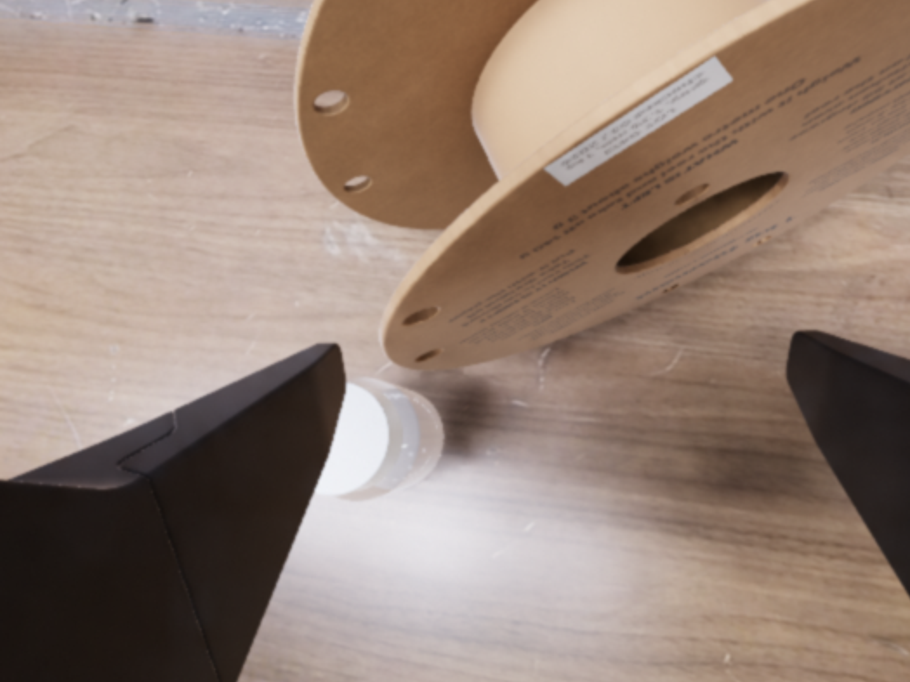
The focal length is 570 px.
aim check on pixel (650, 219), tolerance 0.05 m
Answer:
Yes.
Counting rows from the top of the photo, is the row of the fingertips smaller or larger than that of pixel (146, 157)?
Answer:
Larger.
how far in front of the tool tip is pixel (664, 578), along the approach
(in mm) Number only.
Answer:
80
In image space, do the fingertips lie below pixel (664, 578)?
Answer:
No.
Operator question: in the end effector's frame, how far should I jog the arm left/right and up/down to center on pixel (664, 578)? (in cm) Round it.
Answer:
right by 5; down by 15
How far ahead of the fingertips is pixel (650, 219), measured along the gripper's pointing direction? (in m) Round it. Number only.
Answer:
0.04
